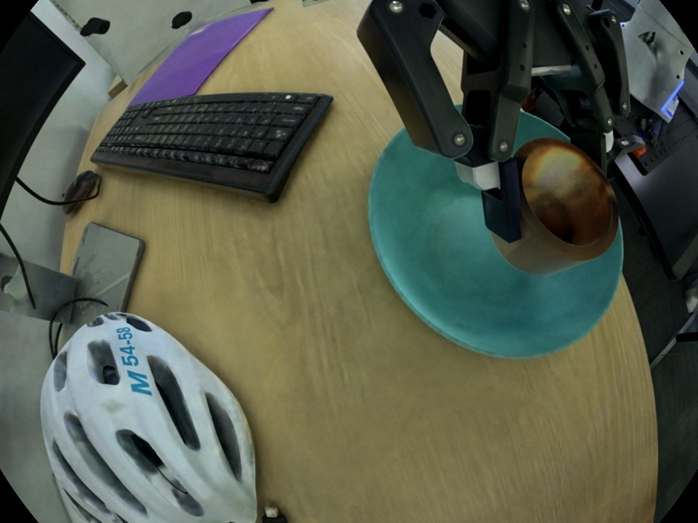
Distance of the black keyboard seen at column 144, row 143 from the lens? No need to be exact.
I'd say 29 cm.

Let me check the distance from the black keyboard seen at column 144, row 143 to the white bike helmet seen at column 125, row 397. No need to be exact.
33 cm

Tell me how far into the scene the black computer mouse seen at column 79, row 191 sits, measured from the camera. No need to be exact.
About 31 cm from the camera.

Does point column 404, row 119 appear deeper in the image than the purple sheet seen at column 194, row 67? (yes/no)
No

how far is the black computer mouse seen at column 79, row 191 from point column 310, row 447 in real life
No need to be exact.
About 53 cm apart.

Hey, which is nearer the camera, point column 252, row 112 or the white bike helmet seen at column 125, row 397?
The closer one is the white bike helmet seen at column 125, row 397.

Compute the depth of point column 308, row 199 in camera coordinates. No need to be exact.
I'd estimate 24 cm.

